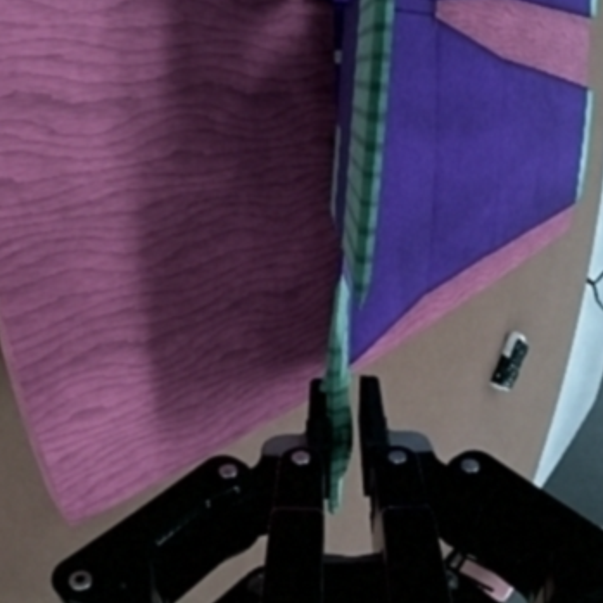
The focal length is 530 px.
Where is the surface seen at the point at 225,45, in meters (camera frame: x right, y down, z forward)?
(-0.026, -0.084, 0.159)

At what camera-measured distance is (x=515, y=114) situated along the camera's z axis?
0.322 meters

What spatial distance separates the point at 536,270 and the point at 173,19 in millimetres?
679

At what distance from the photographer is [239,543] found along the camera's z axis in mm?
135

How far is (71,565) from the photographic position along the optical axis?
0.099 meters

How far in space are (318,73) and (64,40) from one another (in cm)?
10.3

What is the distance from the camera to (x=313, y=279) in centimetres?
22.9

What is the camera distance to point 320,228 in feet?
0.728

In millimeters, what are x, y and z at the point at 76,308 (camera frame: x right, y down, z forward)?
(-69, 3, 153)

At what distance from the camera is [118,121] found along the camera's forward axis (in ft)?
0.467

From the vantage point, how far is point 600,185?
0.892m

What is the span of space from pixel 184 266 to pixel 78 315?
4.1 centimetres

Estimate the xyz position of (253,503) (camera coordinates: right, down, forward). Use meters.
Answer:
(-0.013, 0.052, 0.128)

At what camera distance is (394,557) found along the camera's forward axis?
0.327 feet

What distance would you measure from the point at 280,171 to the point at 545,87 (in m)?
0.276

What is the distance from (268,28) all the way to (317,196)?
2.83 inches

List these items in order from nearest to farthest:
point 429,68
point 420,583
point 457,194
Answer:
point 420,583 → point 429,68 → point 457,194

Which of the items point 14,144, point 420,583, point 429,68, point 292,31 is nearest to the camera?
point 420,583

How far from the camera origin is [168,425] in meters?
0.195

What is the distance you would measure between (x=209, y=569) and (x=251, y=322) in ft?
0.340

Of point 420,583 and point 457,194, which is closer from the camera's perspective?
point 420,583

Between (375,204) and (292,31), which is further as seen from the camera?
(292,31)

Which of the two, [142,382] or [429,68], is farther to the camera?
[429,68]
